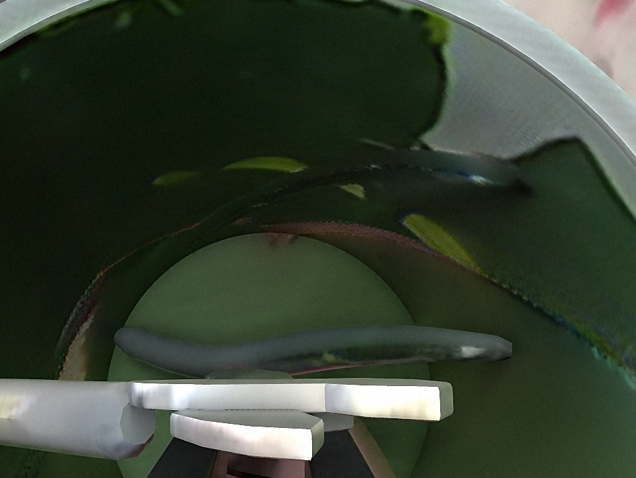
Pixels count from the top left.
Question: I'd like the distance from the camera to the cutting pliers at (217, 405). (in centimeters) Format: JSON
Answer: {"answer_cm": 8.9}

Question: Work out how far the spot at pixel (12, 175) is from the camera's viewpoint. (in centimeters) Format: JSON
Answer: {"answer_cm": 15.2}

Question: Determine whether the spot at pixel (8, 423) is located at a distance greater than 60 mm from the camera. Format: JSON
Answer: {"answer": true}

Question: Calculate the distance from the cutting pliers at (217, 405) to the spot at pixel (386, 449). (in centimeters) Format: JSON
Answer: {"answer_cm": 16.7}

